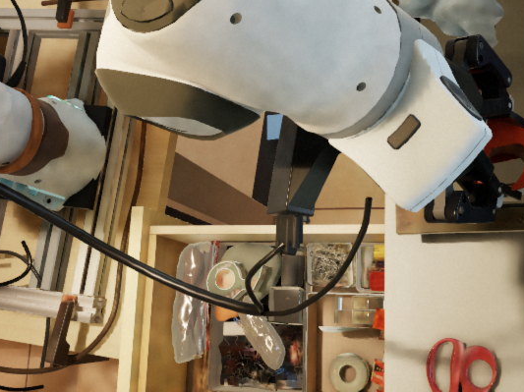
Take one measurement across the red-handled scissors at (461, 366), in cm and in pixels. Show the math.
Physical size ≈ 4.8 cm
Endpoints: (461, 342), (461, 385)
Apparent size = 385 - 342 = 43 px
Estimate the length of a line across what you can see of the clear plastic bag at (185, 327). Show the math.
Physical size ≈ 5.4 cm
Endpoints: (172, 327), (208, 327)
Apparent size = 208 - 172 = 36 px
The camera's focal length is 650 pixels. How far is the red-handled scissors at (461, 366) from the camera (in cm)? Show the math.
Depth = focal length * physical size / apparent size = 650 * 4.8 / 43 = 72.6 cm
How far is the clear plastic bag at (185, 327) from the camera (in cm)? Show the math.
Depth = focal length * physical size / apparent size = 650 * 5.4 / 36 = 97.5 cm
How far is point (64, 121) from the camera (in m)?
0.980
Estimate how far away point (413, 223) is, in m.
0.736
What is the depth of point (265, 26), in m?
0.293
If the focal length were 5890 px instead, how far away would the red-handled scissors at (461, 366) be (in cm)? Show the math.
Depth = focal length * physical size / apparent size = 5890 * 4.8 / 43 = 657.5 cm
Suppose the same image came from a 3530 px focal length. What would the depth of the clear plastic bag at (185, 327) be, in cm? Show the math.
Depth = focal length * physical size / apparent size = 3530 * 5.4 / 36 = 529.5 cm
